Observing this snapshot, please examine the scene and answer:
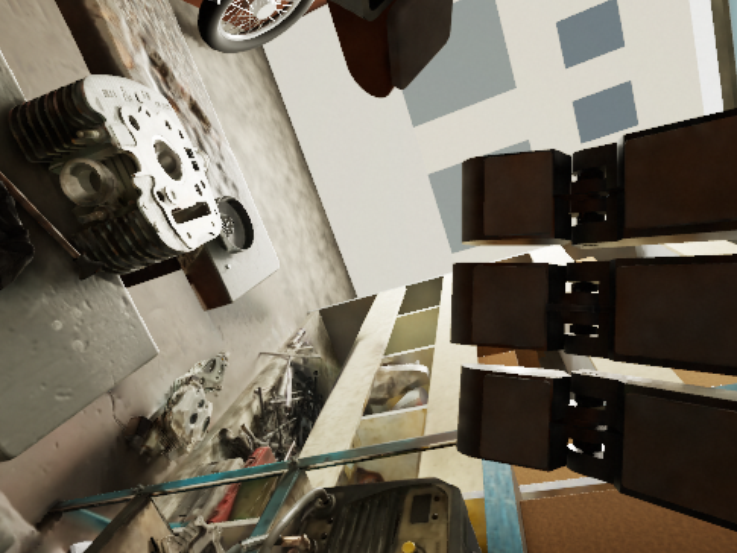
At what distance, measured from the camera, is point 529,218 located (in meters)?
0.13

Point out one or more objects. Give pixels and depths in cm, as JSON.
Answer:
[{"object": "cylinder heads", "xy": [178, 432], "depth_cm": 105.1}]

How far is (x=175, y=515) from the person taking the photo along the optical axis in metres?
0.97

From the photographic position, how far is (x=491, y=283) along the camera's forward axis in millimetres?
139

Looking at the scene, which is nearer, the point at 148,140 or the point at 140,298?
the point at 148,140

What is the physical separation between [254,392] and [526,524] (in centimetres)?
105.1

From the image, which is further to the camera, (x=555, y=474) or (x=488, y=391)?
(x=555, y=474)

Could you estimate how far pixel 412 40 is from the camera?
0.10 metres

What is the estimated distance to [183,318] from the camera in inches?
52.46

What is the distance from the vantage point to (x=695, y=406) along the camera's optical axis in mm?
106

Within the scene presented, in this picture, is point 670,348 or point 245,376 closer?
point 670,348

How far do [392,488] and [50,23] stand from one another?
57.88 inches

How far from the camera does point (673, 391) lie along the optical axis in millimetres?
111

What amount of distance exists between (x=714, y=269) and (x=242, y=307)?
164.6cm

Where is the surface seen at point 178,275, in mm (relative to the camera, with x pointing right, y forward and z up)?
(-616, 1366, -1)

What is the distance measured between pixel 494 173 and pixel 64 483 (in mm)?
1116

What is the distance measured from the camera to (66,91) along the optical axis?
0.36m

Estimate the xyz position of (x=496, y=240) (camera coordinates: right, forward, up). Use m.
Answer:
(0.043, 0.141, 0.012)
